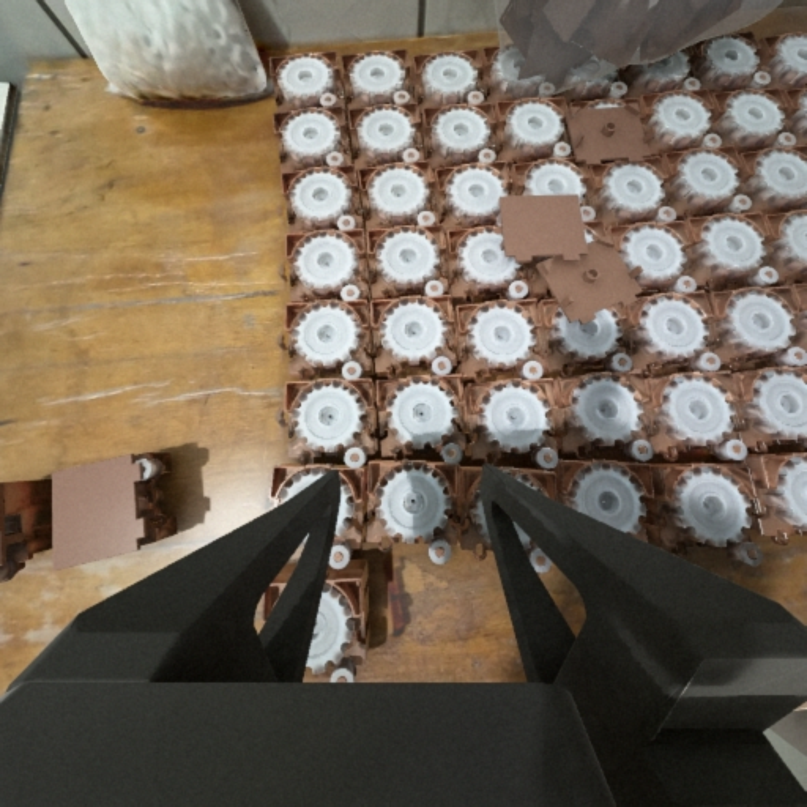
[request] wrist view, how much up or down to line the jaws with the brown flat cover at [583, 297]? Tell me briefly.
[reply] Looks like 7 cm up.
[request] What side-to-side motion aligns the claw with the brown flat cover at [583, 297]? Tell me briefly.
[reply] Probably 12 cm right.
[request] Do you need to move left to be aligned with the surface at [621, 188]? (Y/N)
[reply] N
[request] Work out how the tool tip must move in its own frame to touch the surface at [10, 235]. Answer in a sentence.
[reply] Shift 34 cm left, 11 cm up and 18 cm forward.
